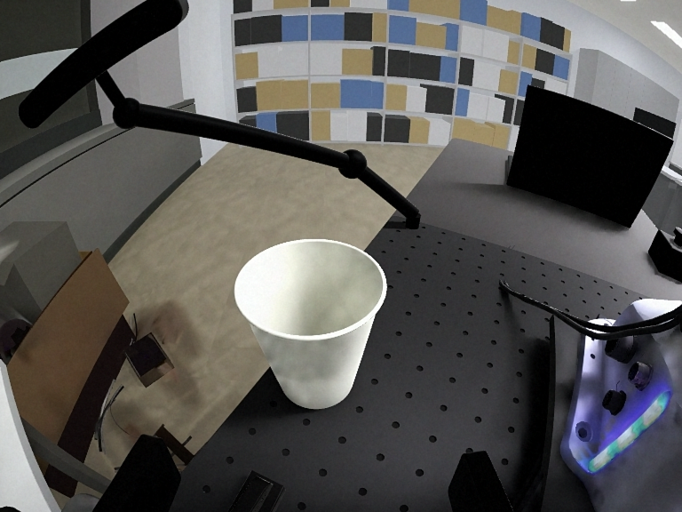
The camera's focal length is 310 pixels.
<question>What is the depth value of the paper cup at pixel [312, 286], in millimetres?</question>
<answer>234 millimetres.</answer>
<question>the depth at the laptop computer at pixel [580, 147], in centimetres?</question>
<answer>The laptop computer at pixel [580, 147] sits about 46.2 centimetres away.</answer>
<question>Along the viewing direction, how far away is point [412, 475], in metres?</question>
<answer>It's about 0.171 metres away.</answer>
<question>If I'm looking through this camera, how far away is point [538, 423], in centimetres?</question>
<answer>19.1 centimetres from the camera.</answer>
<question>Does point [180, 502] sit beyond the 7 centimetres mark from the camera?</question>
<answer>yes</answer>
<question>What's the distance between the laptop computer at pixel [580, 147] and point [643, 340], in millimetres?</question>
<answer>I get 511 millimetres.</answer>
